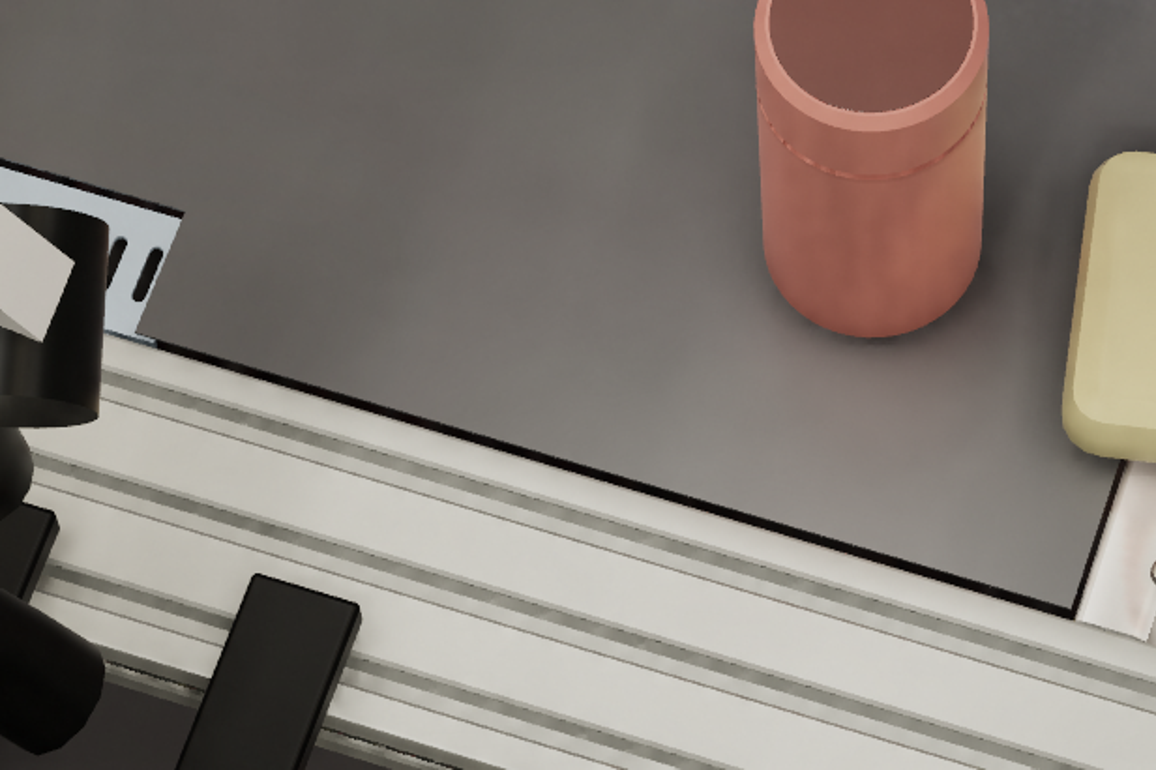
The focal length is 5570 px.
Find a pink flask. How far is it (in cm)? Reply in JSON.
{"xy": [932, 222], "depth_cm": 151.3}
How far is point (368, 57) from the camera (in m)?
1.616
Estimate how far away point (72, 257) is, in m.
1.220
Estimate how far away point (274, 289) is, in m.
1.584
